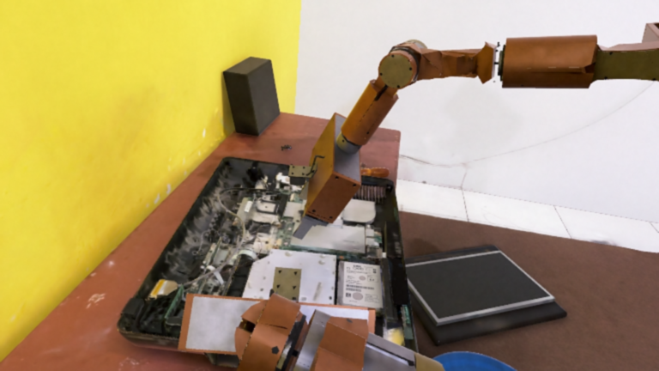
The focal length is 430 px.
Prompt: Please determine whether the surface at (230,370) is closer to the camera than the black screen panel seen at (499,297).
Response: Yes.

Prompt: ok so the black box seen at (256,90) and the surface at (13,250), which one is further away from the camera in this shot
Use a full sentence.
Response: For the black box seen at (256,90) versus the surface at (13,250), the deeper object is the black box seen at (256,90).

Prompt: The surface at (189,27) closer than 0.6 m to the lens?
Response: No.

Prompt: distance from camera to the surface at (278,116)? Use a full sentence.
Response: In camera coordinates, the surface at (278,116) has a depth of 1.26 m.

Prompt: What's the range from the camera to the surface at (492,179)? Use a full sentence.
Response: The surface at (492,179) lies at roughly 1.95 m from the camera.

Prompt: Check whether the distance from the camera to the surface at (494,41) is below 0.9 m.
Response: No.

